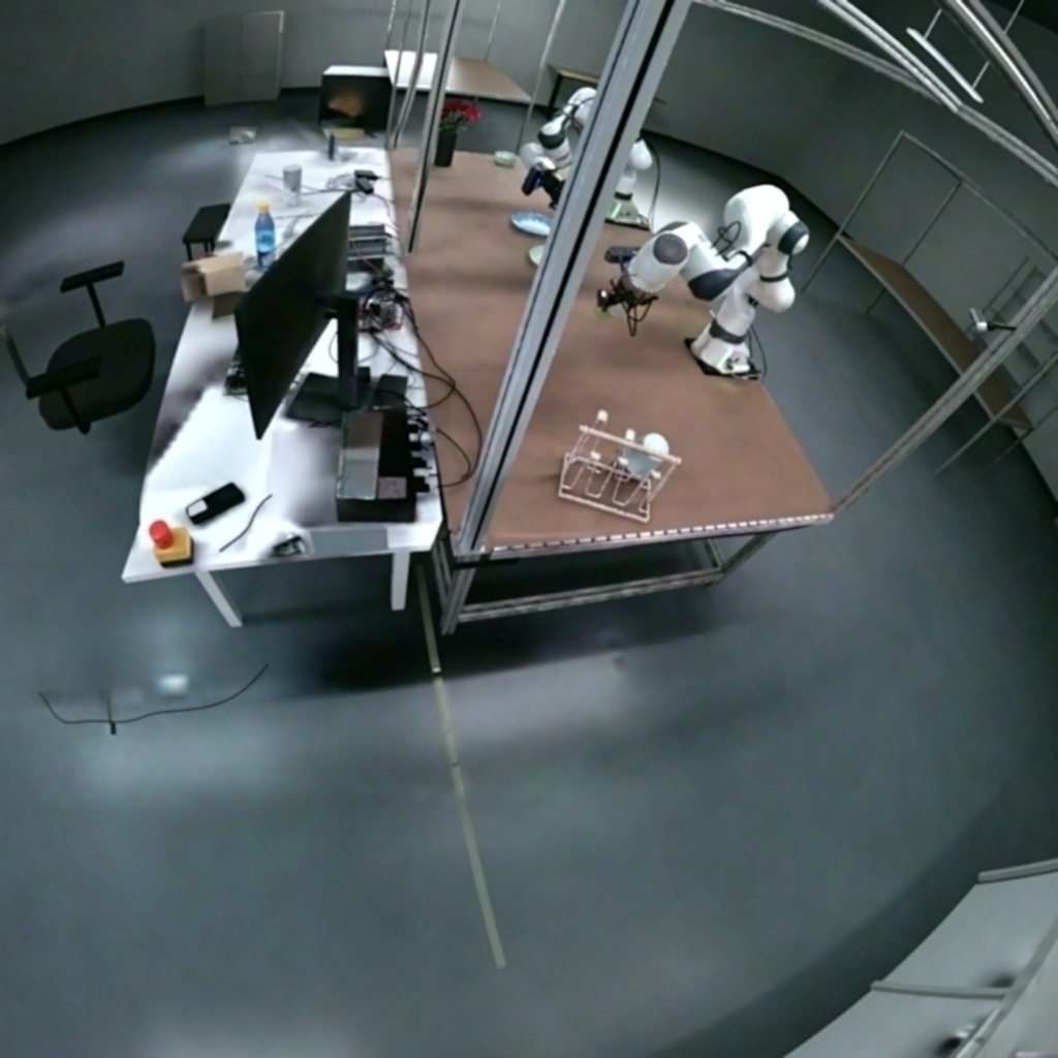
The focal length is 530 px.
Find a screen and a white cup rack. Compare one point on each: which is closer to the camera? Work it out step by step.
Screen: at (284, 289), depth ≈ 81.2 cm
White cup rack: at (583, 430), depth ≈ 110.6 cm
Depths: 81.2 < 110.6
Closer: screen
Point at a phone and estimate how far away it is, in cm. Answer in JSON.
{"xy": [222, 501], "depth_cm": 98.6}
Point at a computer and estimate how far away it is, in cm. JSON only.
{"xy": [369, 457], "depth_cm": 104.7}
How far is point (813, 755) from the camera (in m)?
1.80
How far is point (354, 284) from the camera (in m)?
1.48
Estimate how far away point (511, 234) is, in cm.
186.1
